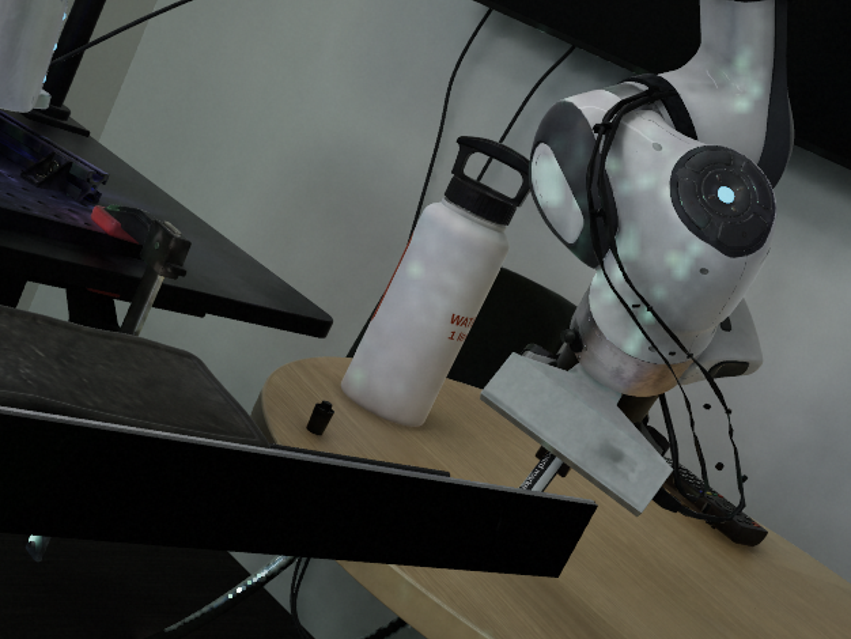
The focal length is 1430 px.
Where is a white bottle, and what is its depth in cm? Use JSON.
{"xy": [446, 273], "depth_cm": 133.5}
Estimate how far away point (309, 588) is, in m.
2.532
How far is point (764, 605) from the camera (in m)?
1.350
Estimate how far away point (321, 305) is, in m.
2.615
